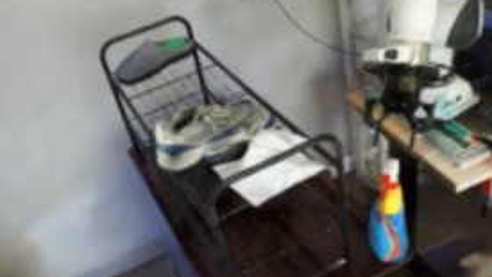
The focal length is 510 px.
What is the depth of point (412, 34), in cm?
101.1
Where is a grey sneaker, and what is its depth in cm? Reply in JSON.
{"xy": [199, 122], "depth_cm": 109.3}
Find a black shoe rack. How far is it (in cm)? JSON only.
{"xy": [301, 147], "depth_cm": 95.3}
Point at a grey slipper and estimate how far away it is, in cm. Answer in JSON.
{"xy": [140, 70], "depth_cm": 145.8}
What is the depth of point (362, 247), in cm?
127.1
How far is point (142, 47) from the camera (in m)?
1.458
